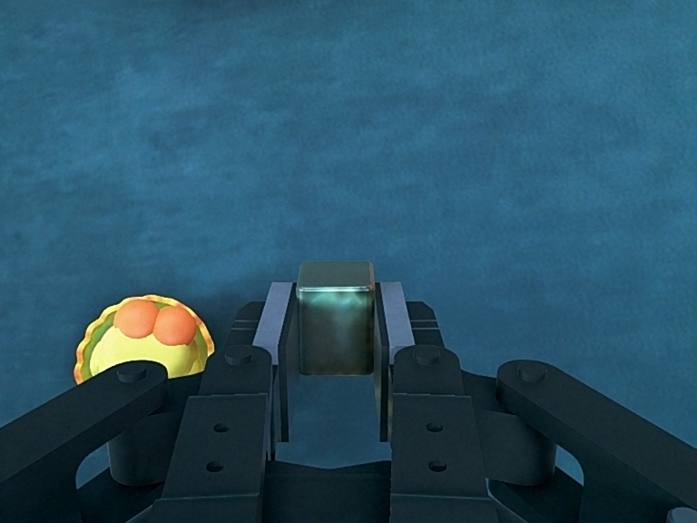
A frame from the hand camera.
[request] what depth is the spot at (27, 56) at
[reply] 278 millimeters
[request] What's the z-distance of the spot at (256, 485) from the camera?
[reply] 89 millimeters
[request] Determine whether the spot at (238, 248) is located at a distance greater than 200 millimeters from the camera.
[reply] yes
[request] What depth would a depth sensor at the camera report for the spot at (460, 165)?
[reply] 265 millimeters
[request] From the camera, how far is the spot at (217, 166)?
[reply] 266 millimeters
